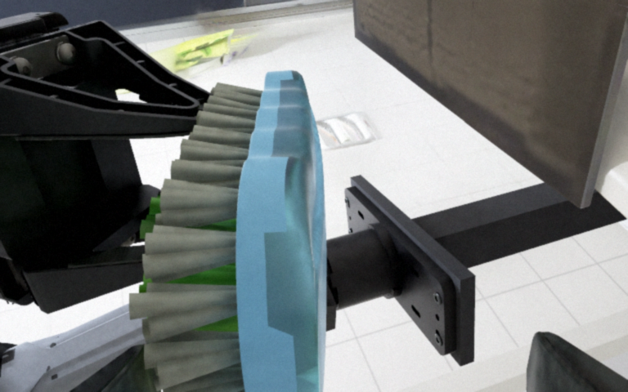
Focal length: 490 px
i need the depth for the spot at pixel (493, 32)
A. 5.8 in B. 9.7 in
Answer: B.
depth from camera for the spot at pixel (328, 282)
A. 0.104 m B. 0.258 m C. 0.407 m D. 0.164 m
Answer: C.
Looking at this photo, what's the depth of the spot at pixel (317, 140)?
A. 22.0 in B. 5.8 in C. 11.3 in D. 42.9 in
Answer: B.
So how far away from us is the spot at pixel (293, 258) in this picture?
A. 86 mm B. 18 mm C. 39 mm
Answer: A.
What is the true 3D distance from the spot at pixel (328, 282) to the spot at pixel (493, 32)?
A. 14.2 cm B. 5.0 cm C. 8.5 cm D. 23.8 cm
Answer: D.
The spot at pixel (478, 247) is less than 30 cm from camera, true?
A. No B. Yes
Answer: A.
